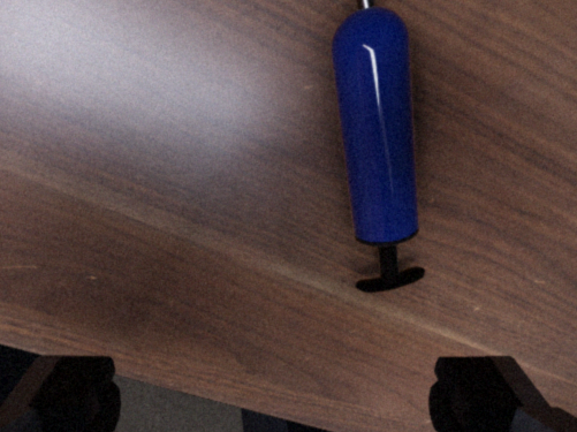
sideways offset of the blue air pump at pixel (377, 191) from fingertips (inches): right: 2.1
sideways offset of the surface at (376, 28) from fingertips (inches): right: 1.7
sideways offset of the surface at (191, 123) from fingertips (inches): left: 1.6
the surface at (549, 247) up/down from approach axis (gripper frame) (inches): down: 2.2
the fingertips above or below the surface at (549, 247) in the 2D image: below
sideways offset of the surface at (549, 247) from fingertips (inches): right: 7.3
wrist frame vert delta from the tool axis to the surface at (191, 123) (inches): up: 1.1
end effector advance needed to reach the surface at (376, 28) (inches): 5.6
